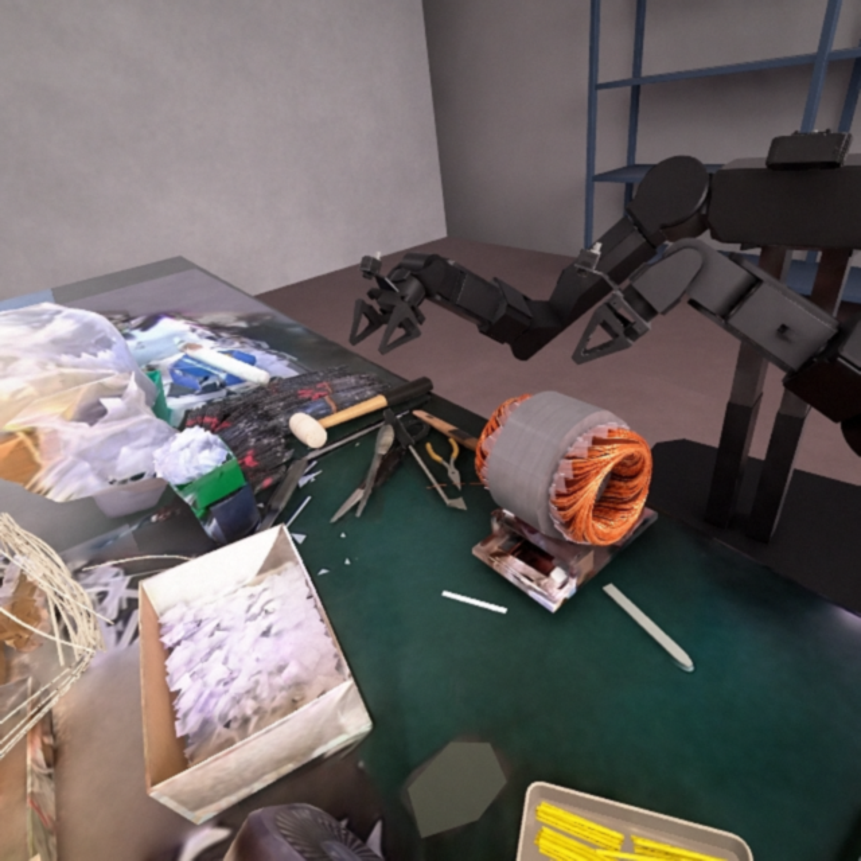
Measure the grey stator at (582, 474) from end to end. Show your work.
Actual size ~ 18.6 cm
Edge pixels: (480, 438), (645, 497)
Size in the image = sqrt((645 - 480)**2 + (497 - 438)**2) = 175 px
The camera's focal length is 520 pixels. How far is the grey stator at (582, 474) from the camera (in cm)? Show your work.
Distance = focal length * actual size / size in the image = 520 * 18.6 / 175 = 55.3 cm
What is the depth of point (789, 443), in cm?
110.4
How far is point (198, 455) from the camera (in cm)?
66.3
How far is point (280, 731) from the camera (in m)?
0.43
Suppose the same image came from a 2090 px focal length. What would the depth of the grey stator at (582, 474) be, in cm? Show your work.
Distance = focal length * actual size / size in the image = 2090 * 18.6 / 175 = 222.1 cm
